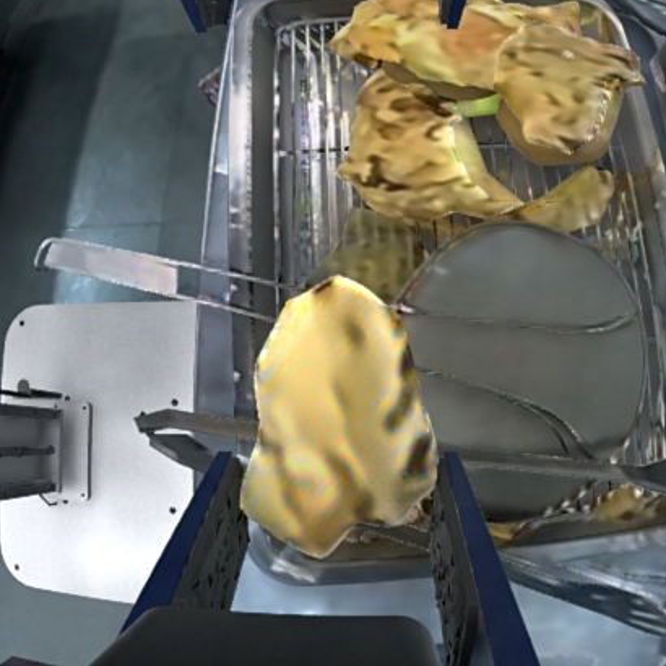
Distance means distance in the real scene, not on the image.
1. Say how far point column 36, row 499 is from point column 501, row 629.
around 100.4 centimetres
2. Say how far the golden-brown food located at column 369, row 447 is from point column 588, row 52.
around 27.7 centimetres
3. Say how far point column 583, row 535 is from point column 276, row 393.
around 24.8 centimetres
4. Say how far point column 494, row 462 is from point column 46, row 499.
around 88.4 centimetres
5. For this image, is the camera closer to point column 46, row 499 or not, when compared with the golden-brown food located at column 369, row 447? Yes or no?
no
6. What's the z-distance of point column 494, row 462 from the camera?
around 24.9 centimetres
